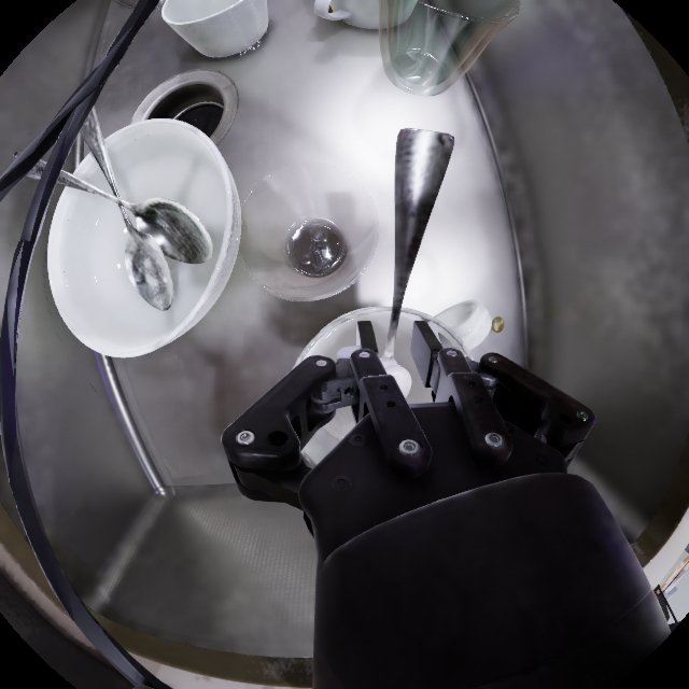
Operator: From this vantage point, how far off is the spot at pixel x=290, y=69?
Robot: 181 mm
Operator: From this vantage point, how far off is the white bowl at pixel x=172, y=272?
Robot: 167 mm
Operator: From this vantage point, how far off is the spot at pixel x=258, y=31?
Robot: 155 mm
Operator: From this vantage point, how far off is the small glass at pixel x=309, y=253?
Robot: 205 mm
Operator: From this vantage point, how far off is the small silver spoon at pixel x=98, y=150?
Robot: 131 mm
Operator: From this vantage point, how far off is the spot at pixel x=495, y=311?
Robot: 226 mm
